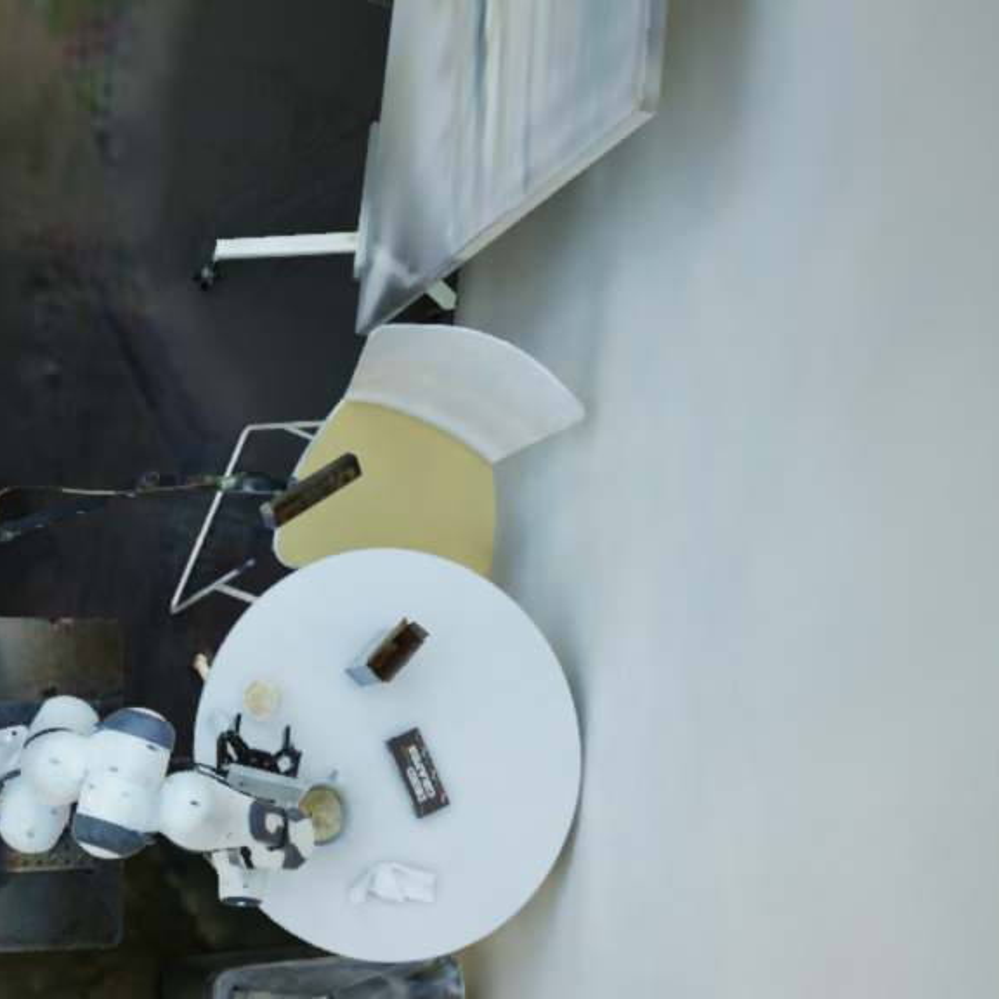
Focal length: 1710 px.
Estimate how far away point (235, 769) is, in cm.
286.0
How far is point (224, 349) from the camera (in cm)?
432.4
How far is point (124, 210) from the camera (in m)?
4.308
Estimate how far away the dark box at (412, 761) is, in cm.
311.8
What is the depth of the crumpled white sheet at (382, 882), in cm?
316.7
